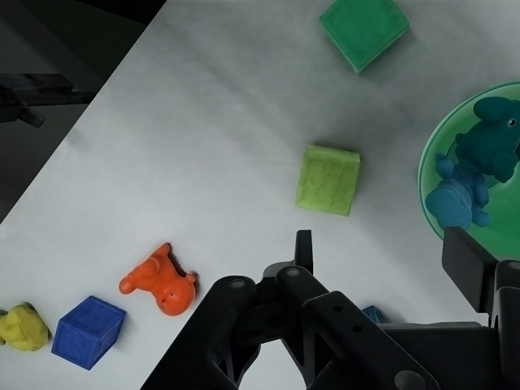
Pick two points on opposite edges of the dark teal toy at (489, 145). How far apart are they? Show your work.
Actual size ≈ 6.7 cm
Opposite edges: (477, 171), (512, 99)
Size in the image = √((512 - 477)² + (171 - 99)²) = 80 px
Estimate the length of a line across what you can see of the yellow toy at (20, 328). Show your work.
Actual size ≈ 6.3 cm
Opposite edges: (20, 304), (20, 350)
Size in the image = 350 - 304 = 46 px
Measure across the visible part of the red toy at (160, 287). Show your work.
Actual size ≈ 8.1 cm
Opposite edges: (139, 263), (182, 313)
Size in the image = √((182 - 139)² + (313 - 263)²) = 66 px
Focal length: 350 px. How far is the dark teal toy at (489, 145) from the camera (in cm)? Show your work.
Distance = focal length × actual size / size in the image = 350 × 6.7 / 80 = 29.3 cm
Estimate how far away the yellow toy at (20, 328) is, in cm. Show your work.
Distance = focal length × actual size / size in the image = 350 × 6.3 / 46 = 47.9 cm
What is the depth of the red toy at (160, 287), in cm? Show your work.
Distance = focal length × actual size / size in the image = 350 × 8.1 / 66 = 43.0 cm
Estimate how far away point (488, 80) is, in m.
0.34
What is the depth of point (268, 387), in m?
0.47
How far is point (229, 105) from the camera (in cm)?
37.3
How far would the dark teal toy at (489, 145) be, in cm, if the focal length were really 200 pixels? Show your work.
Distance = focal length × actual size / size in the image = 200 × 6.7 / 80 = 16.8 cm
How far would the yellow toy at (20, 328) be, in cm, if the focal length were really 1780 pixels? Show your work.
Distance = focal length × actual size / size in the image = 1780 × 6.3 / 46 = 243.8 cm
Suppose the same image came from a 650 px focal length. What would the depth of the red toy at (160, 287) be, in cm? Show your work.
Distance = focal length × actual size / size in the image = 650 × 8.1 / 66 = 79.8 cm
